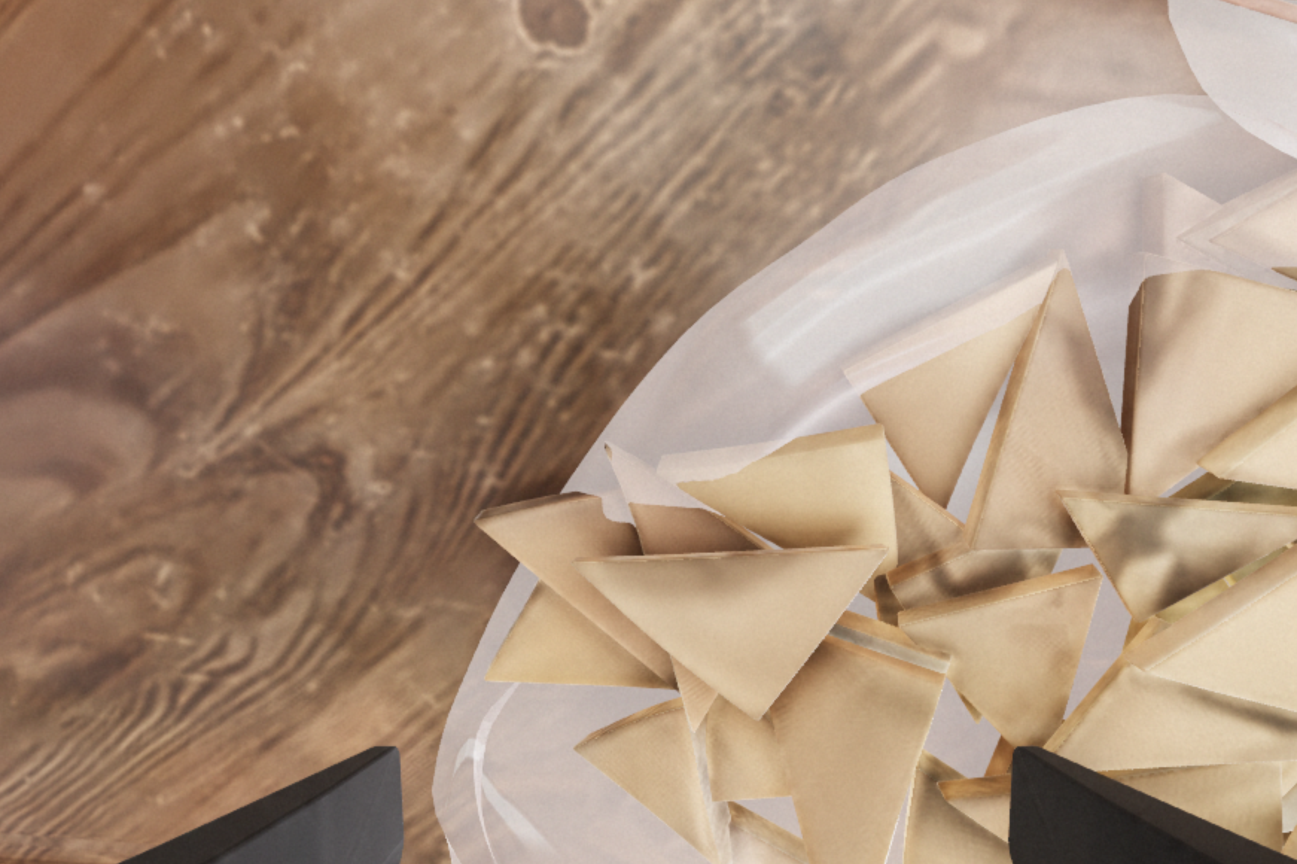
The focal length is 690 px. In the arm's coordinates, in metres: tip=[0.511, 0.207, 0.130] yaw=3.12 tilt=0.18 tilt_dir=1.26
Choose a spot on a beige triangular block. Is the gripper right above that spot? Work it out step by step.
Beige triangular block: pixel (742, 639)
Going straight down, the gripper lands at: (718, 508)
Offset right in the picture: about 0.005 m
Offset up in the picture: about -0.017 m
Picture right, in the arm's axes = (cos(yaw), sin(yaw)) = (cos(3.12), sin(3.12)) = (-1.000, 0.022)
Picture up, in the arm's axes = (-sin(yaw), cos(yaw)) = (-0.022, -1.000)
Move = offset right * picture right + offset up * picture up = 0.005 * (-1.000, 0.022) + (-0.017) * (-0.022, -1.000) = (-0.005, 0.017) m
New position = tip + move = (0.511, 0.207) + (-0.005, 0.017) = (0.506, 0.224) m
Distance to move = sqrt((-0.005)^2 + 0.017^2) = 0.018 m
Lined up (within 0.02 m)? 0.018 < 0.02, so yes
